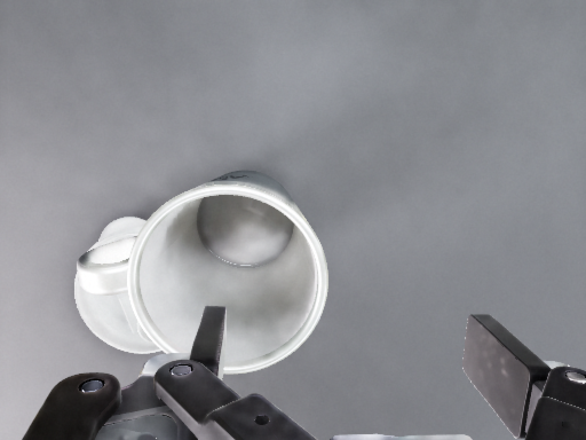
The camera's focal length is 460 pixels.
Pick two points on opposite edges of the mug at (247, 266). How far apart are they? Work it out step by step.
Physical size ≈ 8.5 cm
Edges: (144, 331), (311, 226)
Size in the image = sqrt((311 - 144)^2 + (331 - 226)^2) = 197 px
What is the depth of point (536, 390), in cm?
12.0
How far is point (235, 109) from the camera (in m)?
0.300
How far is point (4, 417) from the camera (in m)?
0.343
